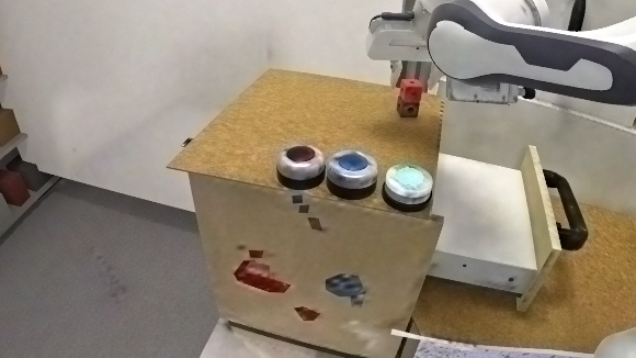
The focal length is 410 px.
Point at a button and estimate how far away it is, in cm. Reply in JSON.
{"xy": [393, 194], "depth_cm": 53.6}
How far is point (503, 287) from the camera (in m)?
0.653
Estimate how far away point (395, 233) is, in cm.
56.4
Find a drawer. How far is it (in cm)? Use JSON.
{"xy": [485, 217], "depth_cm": 70.2}
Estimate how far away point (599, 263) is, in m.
0.783
